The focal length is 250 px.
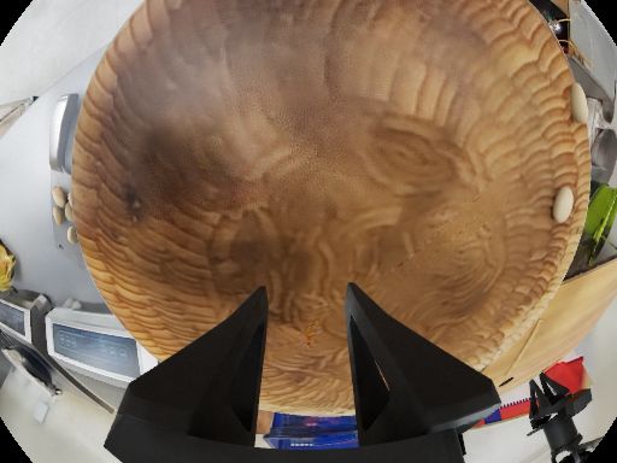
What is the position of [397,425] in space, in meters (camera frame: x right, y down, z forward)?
(0.021, 0.045, 0.043)

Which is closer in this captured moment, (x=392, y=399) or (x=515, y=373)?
(x=392, y=399)

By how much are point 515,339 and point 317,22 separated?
0.359m

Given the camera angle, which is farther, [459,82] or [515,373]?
[515,373]

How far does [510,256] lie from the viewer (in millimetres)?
152

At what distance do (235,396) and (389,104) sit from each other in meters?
0.147

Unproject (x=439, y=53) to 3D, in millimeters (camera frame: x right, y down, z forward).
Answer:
(67, -91, 92)

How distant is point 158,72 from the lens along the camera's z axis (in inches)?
3.75

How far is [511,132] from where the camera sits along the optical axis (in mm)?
108

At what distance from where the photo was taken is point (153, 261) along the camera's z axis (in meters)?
0.151

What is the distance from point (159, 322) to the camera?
184mm

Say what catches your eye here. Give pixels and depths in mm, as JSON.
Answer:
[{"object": "small pale oval food", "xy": [558, 210], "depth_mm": 122}]

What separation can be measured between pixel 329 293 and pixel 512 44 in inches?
8.09

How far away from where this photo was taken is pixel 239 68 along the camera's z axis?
0.321ft

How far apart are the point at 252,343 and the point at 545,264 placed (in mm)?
255

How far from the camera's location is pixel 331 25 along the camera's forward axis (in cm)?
8.8

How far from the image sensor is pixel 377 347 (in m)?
0.062

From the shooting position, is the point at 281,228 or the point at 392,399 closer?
the point at 392,399
